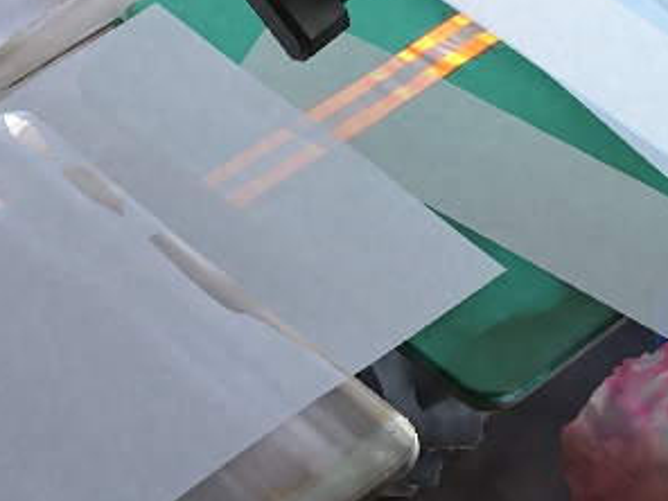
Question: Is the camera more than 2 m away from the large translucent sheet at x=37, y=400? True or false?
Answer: false

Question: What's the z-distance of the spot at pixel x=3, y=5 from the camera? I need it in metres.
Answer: 1.94 m

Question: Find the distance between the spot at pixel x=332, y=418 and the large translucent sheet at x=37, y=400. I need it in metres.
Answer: 0.23 m

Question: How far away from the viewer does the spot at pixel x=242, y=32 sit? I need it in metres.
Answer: 1.88 m

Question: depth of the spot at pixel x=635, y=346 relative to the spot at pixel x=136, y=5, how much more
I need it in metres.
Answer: 0.66 m

